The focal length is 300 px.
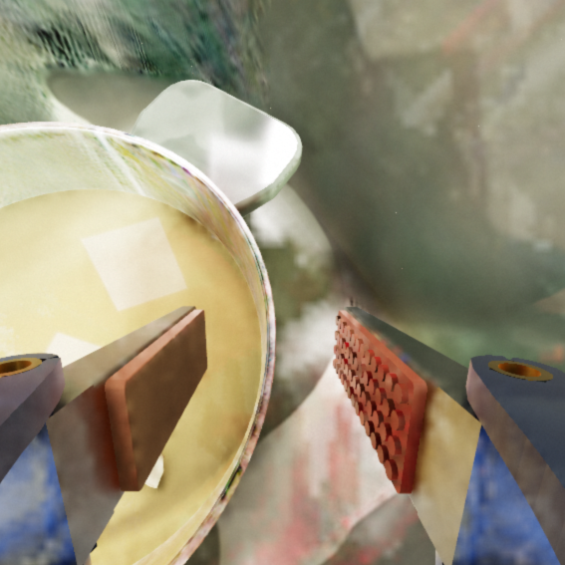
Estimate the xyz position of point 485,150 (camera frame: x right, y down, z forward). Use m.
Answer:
(0.055, -0.032, 0.091)

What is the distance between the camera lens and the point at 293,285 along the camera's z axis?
19.4cm

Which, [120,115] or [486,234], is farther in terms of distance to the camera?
[120,115]

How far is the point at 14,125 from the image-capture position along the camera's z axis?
0.14 m

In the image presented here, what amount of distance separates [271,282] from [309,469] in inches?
4.43

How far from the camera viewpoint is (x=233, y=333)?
138 mm

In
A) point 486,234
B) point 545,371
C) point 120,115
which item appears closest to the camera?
point 545,371

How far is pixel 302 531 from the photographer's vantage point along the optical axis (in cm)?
13.3

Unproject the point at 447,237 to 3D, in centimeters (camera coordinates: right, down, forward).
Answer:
(5.9, -1.2, 11.3)

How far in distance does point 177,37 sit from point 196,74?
19 millimetres

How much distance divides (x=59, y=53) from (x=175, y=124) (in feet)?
0.27

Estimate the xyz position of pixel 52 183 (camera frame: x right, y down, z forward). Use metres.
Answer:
(-0.124, -0.047, 0.167)

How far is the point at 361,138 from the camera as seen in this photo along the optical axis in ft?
0.43

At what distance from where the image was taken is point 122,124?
22.3cm

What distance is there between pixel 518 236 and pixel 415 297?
56mm

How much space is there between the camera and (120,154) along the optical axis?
0.15m

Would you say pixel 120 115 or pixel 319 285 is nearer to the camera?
pixel 319 285

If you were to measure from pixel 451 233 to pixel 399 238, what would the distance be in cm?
2.6

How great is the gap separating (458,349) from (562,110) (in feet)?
0.30

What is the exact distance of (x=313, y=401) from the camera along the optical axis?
16.3 cm

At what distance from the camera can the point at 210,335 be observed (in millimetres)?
137

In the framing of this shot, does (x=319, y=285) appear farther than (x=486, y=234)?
Yes

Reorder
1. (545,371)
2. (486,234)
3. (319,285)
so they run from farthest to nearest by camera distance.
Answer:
(319,285) → (486,234) → (545,371)
